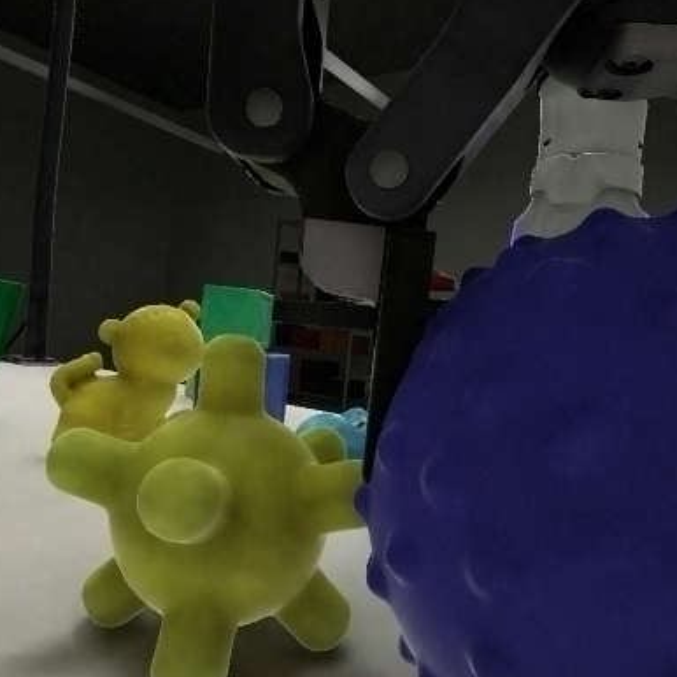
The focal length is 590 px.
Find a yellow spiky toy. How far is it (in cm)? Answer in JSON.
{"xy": [269, 491], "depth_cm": 11.8}
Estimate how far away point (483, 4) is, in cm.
7.3
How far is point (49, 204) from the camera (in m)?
0.718
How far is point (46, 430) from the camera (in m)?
0.354
